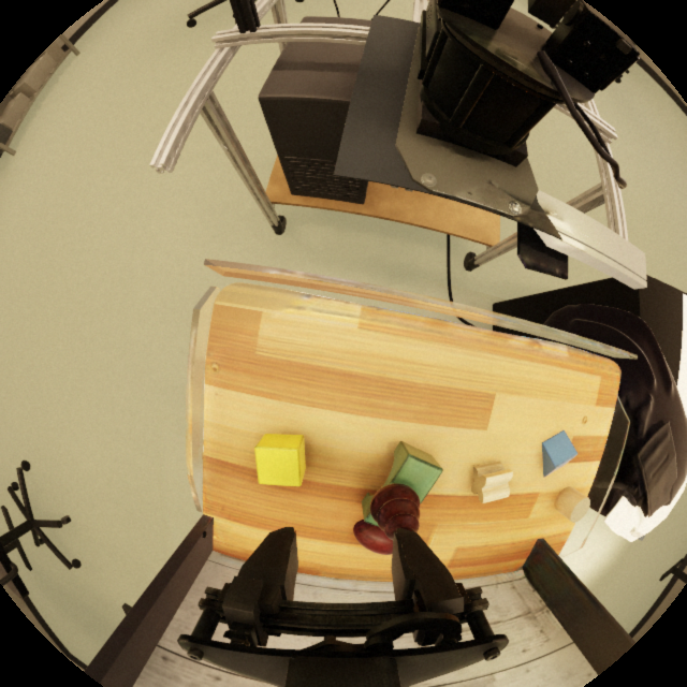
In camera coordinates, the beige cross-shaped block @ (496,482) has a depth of 0.180 metres.
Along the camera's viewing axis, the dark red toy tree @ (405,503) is 0.152 metres out.
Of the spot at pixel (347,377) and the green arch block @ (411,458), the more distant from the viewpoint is the spot at pixel (347,377).
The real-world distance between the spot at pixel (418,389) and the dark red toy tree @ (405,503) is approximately 0.083 metres.
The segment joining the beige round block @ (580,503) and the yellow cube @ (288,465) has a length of 0.269 metres.
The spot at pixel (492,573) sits 0.208 metres from the camera.
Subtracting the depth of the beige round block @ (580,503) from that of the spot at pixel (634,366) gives 0.072 metres.
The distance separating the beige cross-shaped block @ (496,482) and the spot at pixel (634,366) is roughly 0.298 metres.
